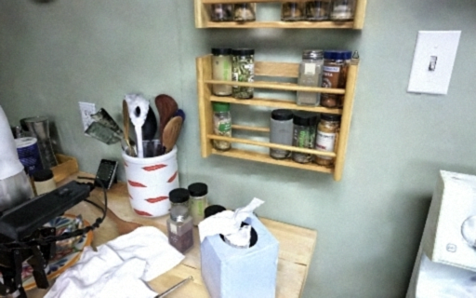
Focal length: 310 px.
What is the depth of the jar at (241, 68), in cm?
66.2
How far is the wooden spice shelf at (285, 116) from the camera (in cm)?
65.9
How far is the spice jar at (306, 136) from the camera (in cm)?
64.8
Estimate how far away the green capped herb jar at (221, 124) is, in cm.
74.1
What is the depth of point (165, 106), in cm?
83.7
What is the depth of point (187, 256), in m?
0.697
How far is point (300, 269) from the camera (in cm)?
66.3
